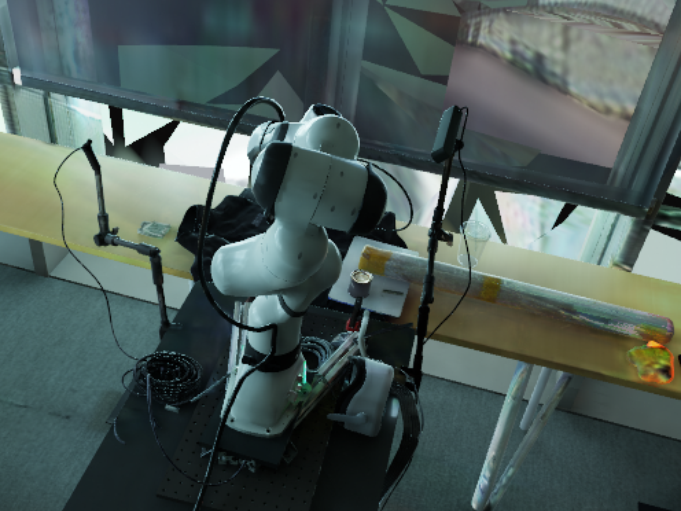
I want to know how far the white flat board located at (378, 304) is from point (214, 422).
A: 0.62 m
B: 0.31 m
A: 0.62 m
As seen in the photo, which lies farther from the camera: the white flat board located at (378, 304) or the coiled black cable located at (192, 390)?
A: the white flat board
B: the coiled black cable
A: the white flat board
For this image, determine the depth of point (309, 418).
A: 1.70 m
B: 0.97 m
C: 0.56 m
A: 1.70 m
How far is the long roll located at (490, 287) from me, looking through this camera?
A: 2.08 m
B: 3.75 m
A: 2.08 m
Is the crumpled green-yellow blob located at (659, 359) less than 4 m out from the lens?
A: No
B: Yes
B: Yes
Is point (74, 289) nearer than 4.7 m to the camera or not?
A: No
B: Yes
B: Yes
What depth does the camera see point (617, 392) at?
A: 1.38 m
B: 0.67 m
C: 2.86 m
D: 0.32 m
C: 2.86 m
